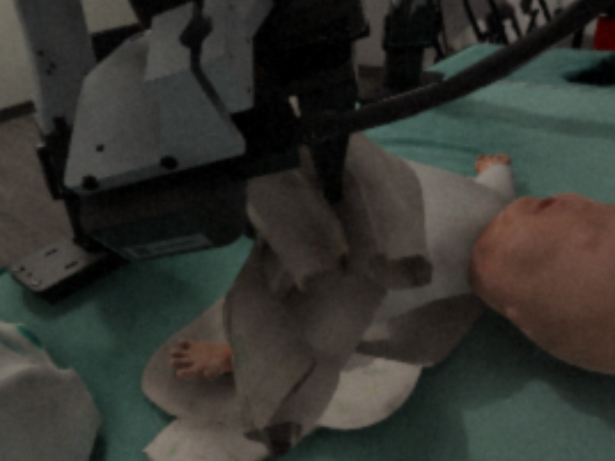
Input: closer to camera: the surface at <611, 60> or the surface at <354, 8>?
Output: Closer: the surface at <354, 8>
Input: How far off is the surface at <281, 285> from whoever took this picture? Round it.
Output: Around 25 cm.
Input: I wonder if the surface at <164, 166> is further away from the camera than the surface at <294, 225>.
Output: No
Input: I want to know how far the surface at <143, 202> is from the camera. Round it.
Output: I'd say 12 cm.
Input: For this image, determine the depth of the surface at <595, 434>. Round it.
Output: 34 cm or so.
Input: Quick check: how far is the surface at <294, 225> from the surface at <595, 434>? Round it.
Output: roughly 26 cm
Input: How far is the surface at <143, 202> located from the surface at <354, 8>? Round it.
Output: Approximately 9 cm.
